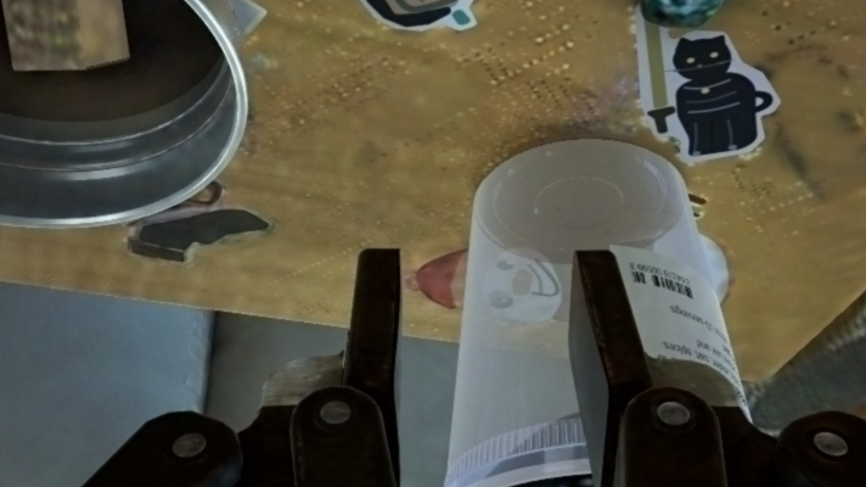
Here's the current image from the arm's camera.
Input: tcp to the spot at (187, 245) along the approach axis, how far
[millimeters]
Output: 240 millimeters.
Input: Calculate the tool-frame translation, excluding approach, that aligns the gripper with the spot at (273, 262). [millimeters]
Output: 78 millimeters to the left, then 156 millimeters down.
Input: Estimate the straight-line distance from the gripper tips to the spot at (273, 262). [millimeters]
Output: 301 millimeters.
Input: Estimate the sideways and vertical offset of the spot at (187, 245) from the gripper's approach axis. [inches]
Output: 4 inches to the left, then 6 inches down.
